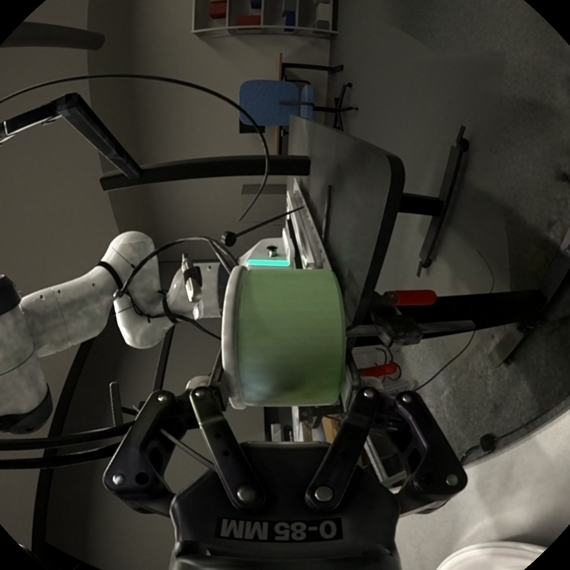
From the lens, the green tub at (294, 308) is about 0.141m away.
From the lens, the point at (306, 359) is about 0.134m away.
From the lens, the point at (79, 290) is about 0.332m away.
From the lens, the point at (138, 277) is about 0.434m away.
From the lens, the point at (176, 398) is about 0.109m away.
